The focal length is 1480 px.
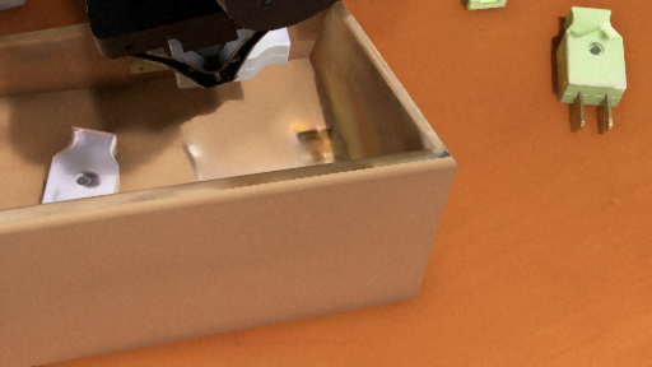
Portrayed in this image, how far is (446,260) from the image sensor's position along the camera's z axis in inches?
24.74

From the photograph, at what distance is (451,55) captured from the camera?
2.236 feet

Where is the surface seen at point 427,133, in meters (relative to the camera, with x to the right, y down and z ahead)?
(0.036, -0.018, 0.529)

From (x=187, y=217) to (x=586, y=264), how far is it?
0.674ft

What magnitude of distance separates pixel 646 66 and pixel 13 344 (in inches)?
12.59

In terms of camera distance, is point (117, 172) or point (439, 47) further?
point (439, 47)

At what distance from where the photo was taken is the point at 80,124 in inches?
24.58

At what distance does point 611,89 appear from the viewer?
0.664 metres

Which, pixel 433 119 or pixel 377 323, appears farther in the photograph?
pixel 433 119

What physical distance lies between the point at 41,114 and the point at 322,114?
0.394 ft

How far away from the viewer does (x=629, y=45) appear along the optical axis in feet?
2.283

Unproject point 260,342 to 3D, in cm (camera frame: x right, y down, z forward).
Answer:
(-2.7, 6.4, 60.0)

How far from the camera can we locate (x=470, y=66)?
26.75 inches

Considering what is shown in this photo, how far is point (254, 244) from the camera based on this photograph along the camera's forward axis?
0.536 meters

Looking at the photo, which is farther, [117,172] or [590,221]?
[590,221]

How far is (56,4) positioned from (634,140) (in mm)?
270

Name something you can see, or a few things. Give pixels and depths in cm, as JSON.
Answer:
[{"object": "white plug", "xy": [241, 74], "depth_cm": 56.7}, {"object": "green spare plug", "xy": [594, 70], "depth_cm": 66.6}]

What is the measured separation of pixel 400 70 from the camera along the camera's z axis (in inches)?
26.54
